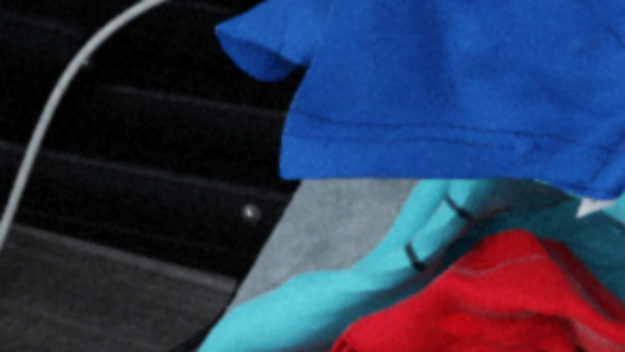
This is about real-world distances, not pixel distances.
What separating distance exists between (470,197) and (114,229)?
4.347 ft

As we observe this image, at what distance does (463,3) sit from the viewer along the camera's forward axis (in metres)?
1.710

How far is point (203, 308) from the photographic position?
316.3cm

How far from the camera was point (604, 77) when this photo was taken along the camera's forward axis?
1715 millimetres

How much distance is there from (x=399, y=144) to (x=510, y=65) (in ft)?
0.147

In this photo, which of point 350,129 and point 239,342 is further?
point 239,342

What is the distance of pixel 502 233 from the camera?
1.897m

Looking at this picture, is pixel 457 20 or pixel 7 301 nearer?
pixel 457 20

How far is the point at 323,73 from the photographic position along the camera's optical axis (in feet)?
5.566

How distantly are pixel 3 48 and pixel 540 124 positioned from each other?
1.579 meters

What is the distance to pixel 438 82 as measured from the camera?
5.612 feet

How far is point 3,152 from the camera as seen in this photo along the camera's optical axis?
127.36 inches

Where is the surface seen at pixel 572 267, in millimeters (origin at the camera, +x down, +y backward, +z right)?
(32, -1911, 90)

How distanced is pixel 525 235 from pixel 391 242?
1.85 inches

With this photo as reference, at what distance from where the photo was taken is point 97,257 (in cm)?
322.3

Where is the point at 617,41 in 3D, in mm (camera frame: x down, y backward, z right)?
(-42, -1715, 95)

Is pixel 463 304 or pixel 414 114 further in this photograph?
pixel 463 304
